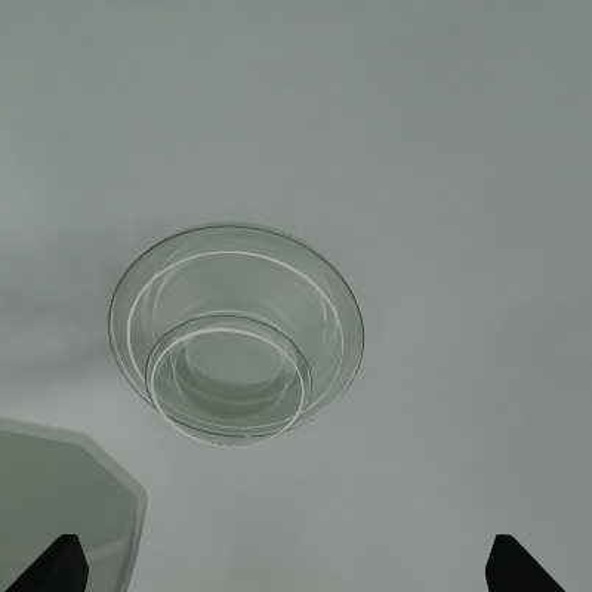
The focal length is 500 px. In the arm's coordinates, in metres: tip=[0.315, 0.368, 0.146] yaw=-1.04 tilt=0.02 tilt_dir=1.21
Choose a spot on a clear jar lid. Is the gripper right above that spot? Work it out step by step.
Clear jar lid: at (218, 339)
Going straight down, the gripper lands at: (291, 373)
Offset right in the picture ≈ -0.023 m
Offset up in the picture ≈ 0.012 m
Picture right, in the arm's axes = (cos(yaw), sin(yaw)) = (cos(-1.04), sin(-1.04)) = (0.506, -0.862)
Picture up, in the arm's axes = (-sin(yaw), cos(yaw)) = (0.862, 0.506)
Move = offset right × picture right + offset up × picture up = -0.023 × (0.506, -0.862) + 0.012 × (0.862, 0.506) = (-0.001, 0.026) m
Target = tip + move = (0.315, 0.368) + (-0.001, 0.026) = (0.314, 0.394) m
Length of the move = √((-0.001)² + 0.026²) = 0.026 m
Lined up (within 0.02 m)? 0.026 ≥ 0.02, so no
